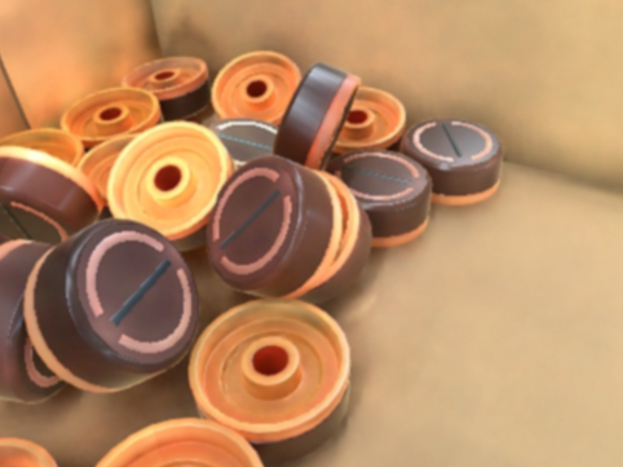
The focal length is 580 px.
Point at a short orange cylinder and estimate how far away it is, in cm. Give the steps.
Position in the image: (145, 99)
Opposite edges: (60, 127), (209, 75)
Apparent size = √((209 - 60)² + (127 - 75)²) = 158 px
True size ≈ 4.6 cm
Distance from the camera = focal length × true size / apparent size = 580 × 4.6 / 158 = 16.9 cm
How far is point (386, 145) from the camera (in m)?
0.152
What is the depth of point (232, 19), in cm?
18.1
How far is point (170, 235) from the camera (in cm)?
11.5
